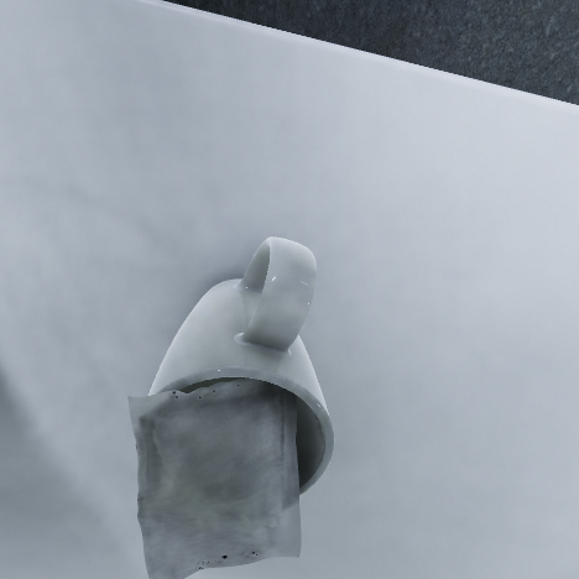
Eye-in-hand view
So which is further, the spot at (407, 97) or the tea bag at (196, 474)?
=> spot at (407, 97)
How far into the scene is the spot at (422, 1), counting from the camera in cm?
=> 97.8
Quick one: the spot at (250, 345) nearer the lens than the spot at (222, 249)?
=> Yep.
